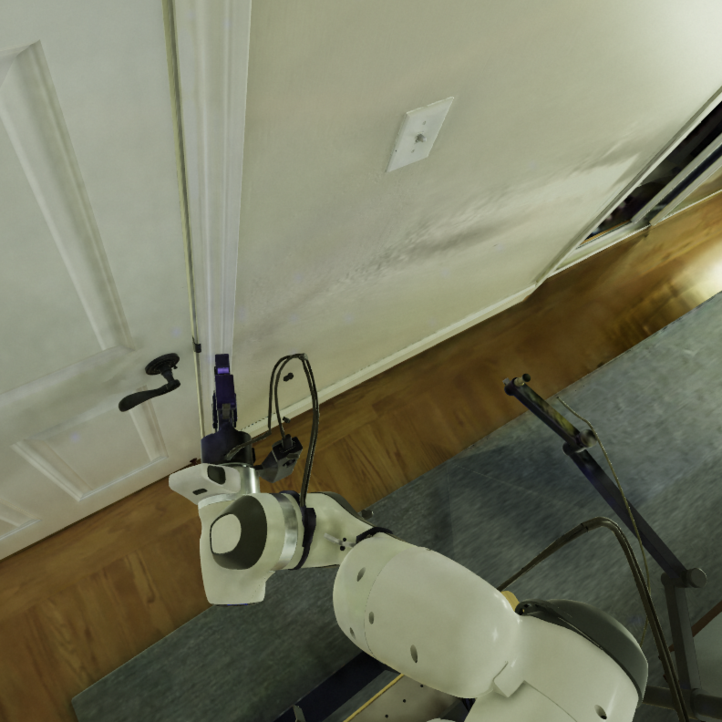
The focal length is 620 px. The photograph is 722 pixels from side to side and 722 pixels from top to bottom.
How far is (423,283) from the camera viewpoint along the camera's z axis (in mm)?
1578

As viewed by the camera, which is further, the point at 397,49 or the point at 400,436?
the point at 400,436

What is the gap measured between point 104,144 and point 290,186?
0.958ft

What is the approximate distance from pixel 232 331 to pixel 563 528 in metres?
1.506

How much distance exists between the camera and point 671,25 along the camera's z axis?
104.3 centimetres

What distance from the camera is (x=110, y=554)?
5.956 feet

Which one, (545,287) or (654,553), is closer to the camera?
(654,553)

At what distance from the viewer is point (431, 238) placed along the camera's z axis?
1.321 metres

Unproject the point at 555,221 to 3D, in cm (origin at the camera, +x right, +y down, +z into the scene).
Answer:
(55.0, -39.8, 174.6)

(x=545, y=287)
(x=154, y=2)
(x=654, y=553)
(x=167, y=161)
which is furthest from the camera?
(x=545, y=287)

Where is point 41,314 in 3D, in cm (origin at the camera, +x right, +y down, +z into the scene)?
(-41.4, -6.0, 78.6)

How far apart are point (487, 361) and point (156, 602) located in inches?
54.64

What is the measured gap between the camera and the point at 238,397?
1.581 m

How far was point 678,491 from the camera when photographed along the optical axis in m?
2.285

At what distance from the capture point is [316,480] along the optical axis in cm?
202.5

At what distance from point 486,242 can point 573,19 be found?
73.2cm

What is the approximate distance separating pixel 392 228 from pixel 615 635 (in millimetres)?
806

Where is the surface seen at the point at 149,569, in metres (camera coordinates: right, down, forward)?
(-0.626, 0.616, 1.823)

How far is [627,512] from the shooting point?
99.8cm

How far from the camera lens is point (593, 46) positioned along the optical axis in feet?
3.141

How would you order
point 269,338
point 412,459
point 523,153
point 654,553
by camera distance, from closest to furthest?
point 654,553 < point 523,153 < point 269,338 < point 412,459

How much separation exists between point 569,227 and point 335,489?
1112 mm

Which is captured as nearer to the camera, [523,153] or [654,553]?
[654,553]
